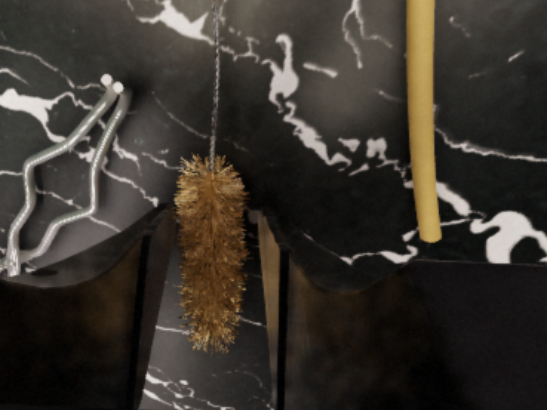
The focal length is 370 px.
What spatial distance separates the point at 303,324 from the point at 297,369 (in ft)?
0.05

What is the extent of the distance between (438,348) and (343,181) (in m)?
0.11

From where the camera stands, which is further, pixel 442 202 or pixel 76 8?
pixel 442 202

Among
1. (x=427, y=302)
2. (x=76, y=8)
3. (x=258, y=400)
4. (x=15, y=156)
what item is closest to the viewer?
(x=427, y=302)

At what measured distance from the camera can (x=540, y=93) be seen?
12.3 cm

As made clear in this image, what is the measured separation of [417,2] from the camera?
0.335 ft

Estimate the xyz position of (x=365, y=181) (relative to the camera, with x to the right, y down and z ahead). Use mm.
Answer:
(33, -10, 143)

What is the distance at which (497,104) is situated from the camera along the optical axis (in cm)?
12.5

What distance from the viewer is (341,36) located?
11.4 centimetres

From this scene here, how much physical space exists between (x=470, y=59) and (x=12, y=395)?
0.445ft

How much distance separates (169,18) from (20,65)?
0.206ft

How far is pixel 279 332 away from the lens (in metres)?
0.11

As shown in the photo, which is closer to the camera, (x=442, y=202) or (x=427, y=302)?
(x=427, y=302)

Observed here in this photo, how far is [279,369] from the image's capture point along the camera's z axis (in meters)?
0.11

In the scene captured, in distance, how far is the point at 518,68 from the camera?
4.67 inches

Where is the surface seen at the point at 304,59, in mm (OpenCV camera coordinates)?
(10, -48, 118)

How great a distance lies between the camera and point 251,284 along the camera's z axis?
176 mm

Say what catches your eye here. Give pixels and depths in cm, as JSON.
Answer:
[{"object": "brown test tube brush", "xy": [205, 246], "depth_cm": 13.5}]
